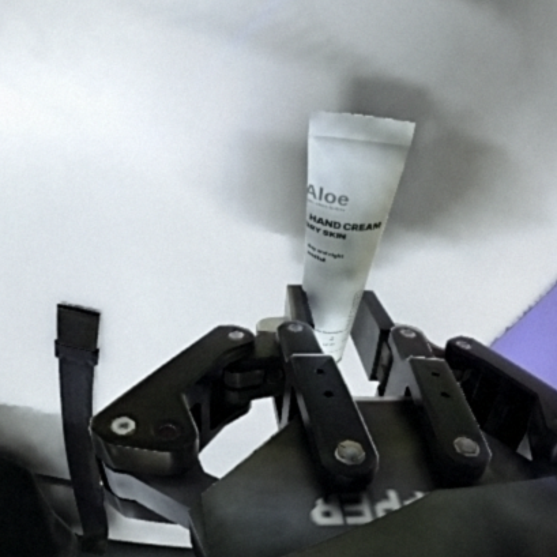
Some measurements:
3D dist the surface at (377, 213) to the white tube near (335, 239) (centimetres):
1.7
3D dist the surface at (503, 30) to the surface at (17, 225) (centimetres):
23.8
the surface at (527, 168)–the surface at (218, 546) distance (centimetres):
21.1
the white tube near (335, 239) distance from viewpoint (centimetres):
14.1
